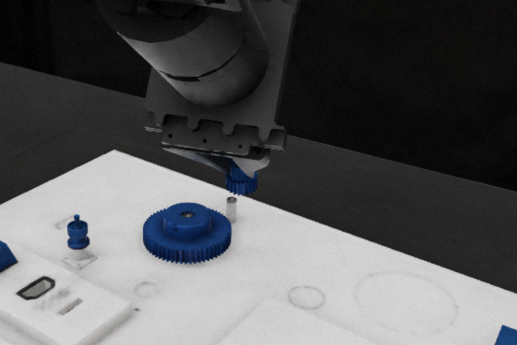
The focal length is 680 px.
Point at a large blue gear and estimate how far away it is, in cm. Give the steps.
Pixel: (194, 235)
Endpoints: (143, 233), (231, 233)
Apparent span = 231 - 143 = 88 px
Physical span ≈ 6.1 cm
Depth = focal length · physical span / apparent span = 680 · 6.1 / 88 = 47.1 cm
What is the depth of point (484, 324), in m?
0.405
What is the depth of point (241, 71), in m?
0.331
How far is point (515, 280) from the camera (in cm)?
45.7
